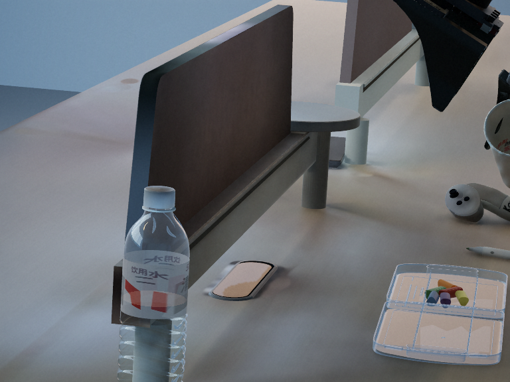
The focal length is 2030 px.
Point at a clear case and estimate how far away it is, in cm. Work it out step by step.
Location: (415, 321)
Edges: (382, 309), (503, 319)
Apparent size = √((503 − 382)² + (319 − 309)²) = 121 px
True size ≈ 14.4 cm
Distance = focal length × true size / apparent size = 2030 × 14.4 / 121 = 241.6 cm
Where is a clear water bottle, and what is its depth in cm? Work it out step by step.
Location: (153, 319)
Edges: (121, 295), (187, 298)
Apparent size = √((187 − 121)² + (298 − 295)²) = 66 px
True size ≈ 6.4 cm
Distance = focal length × true size / apparent size = 2030 × 6.4 / 66 = 196.8 cm
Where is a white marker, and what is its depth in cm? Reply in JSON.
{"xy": [504, 256], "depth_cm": 273.7}
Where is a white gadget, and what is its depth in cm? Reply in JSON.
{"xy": [465, 198], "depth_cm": 298.3}
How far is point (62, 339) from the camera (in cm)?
222.4
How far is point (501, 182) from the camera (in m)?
3.295
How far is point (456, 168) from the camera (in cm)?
339.5
